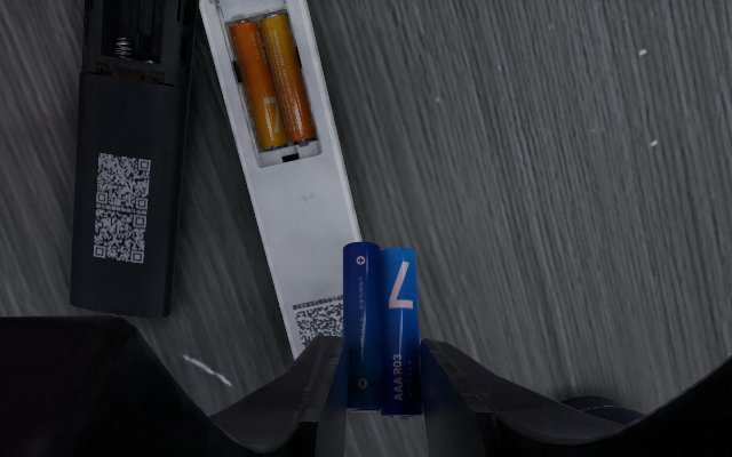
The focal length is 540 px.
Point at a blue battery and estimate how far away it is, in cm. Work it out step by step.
Pixel: (367, 282)
Edge pixels: (361, 241), (363, 412)
Apparent size = √((363 - 361)² + (412 - 241)²) = 171 px
True size ≈ 4.3 cm
Distance from the camera = focal length × true size / apparent size = 540 × 4.3 / 171 = 13.6 cm
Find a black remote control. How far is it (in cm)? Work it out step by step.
Pixel: (110, 238)
Edge pixels: (75, 151), (184, 160)
Apparent size = √((184 - 75)² + (160 - 151)²) = 109 px
True size ≈ 4.0 cm
Distance from the camera = focal length × true size / apparent size = 540 × 4.0 / 109 = 19.8 cm
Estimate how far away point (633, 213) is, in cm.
21.7
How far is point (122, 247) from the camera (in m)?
0.206
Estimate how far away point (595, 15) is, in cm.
20.3
